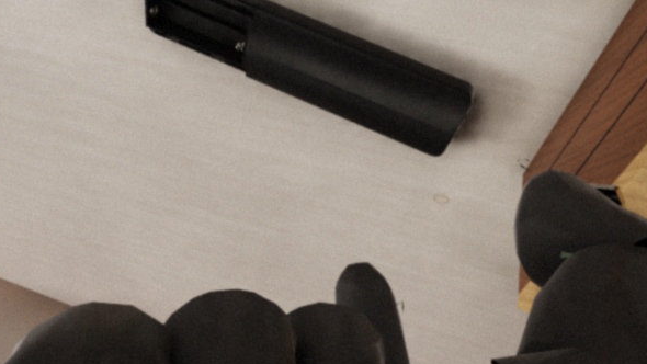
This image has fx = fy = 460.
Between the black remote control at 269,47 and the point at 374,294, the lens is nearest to the point at 374,294.
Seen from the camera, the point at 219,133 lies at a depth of 0.257 m.
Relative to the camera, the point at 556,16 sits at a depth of 0.160 m.
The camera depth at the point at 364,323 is 0.075 m.
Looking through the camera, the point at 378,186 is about 0.243 m away.
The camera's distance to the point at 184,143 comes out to 0.273 m.
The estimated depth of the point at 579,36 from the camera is 0.162 m.
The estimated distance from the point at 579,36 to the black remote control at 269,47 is 0.118 m.
